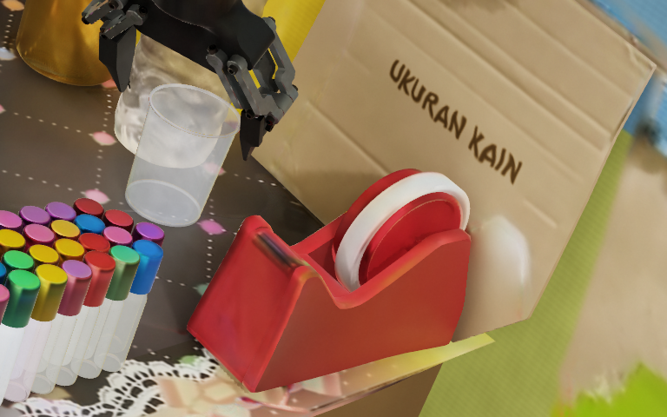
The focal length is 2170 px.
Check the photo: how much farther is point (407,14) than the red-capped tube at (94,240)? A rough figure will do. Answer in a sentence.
The distance from the camera to point (407,14) exceeds that to the red-capped tube at (94,240) by 8 inches.
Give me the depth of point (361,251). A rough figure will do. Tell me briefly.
The distance between the lens and point (361,251) is 47 inches.
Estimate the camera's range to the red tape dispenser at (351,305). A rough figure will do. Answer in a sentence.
The camera sees the red tape dispenser at (351,305) at a depth of 46 inches.
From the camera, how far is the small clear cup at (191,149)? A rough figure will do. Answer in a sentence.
In this image, the depth of the small clear cup at (191,149) is roughly 49 inches.
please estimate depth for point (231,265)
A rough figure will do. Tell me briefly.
Point (231,265) sits 46 inches from the camera.
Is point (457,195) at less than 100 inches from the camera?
Yes
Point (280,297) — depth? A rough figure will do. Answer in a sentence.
From the viewpoint of this photo, point (280,297) is 45 inches away.
